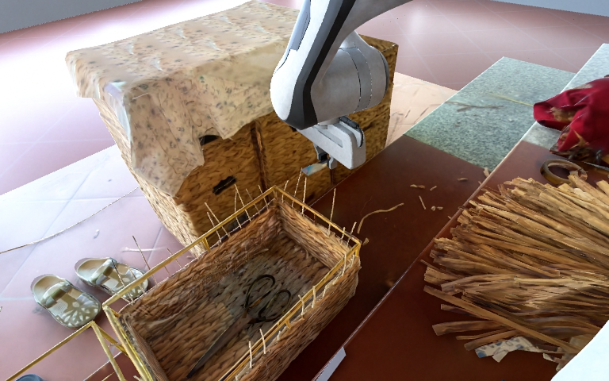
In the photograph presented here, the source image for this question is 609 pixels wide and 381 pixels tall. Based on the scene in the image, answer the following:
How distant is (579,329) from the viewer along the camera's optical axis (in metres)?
0.461

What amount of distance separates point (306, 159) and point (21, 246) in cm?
98.2

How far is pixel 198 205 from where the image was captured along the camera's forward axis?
77.5 cm

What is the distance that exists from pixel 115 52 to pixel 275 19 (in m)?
0.395

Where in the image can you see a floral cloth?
(228,54)

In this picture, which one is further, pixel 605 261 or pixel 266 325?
pixel 266 325

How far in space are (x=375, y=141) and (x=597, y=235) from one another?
0.804 m

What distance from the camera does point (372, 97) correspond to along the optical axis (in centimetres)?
46.7

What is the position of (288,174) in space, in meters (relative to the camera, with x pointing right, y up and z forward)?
(-0.049, 0.049, 0.951)

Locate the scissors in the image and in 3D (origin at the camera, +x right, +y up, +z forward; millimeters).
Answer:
[223, 338], at (-164, -299, 641)

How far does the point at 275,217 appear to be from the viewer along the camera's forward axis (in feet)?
2.587

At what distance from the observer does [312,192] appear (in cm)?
110.6

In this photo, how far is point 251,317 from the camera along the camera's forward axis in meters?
0.660

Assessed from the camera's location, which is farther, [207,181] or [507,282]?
[207,181]

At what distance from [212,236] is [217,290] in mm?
173

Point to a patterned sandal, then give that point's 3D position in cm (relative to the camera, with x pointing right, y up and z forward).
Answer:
[47, 293], at (-68.3, -27.3, 84.2)

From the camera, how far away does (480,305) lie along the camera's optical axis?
51.7 centimetres

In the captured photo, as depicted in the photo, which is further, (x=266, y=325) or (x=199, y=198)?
(x=199, y=198)

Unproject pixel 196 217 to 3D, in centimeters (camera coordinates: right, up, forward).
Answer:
(-27.0, -6.6, 79.1)

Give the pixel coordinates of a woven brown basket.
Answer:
(300,254)

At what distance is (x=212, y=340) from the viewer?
0.652 m
